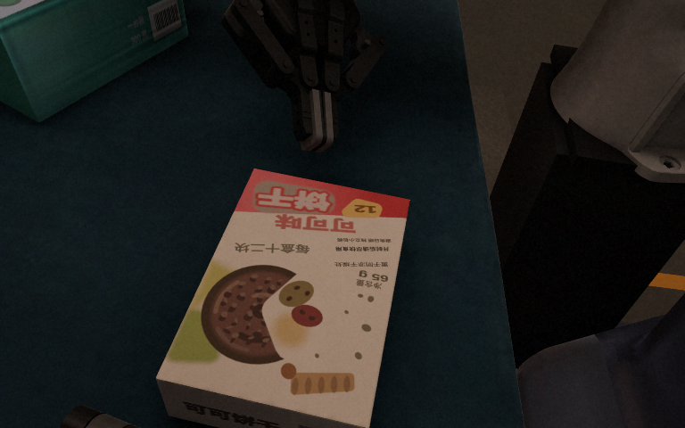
sensor-to-snack box located at x=270, y=314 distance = 12 inches
sensor-to-spot at x=321, y=45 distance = 16 inches
sensor-to-spot at x=511, y=212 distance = 23 inches
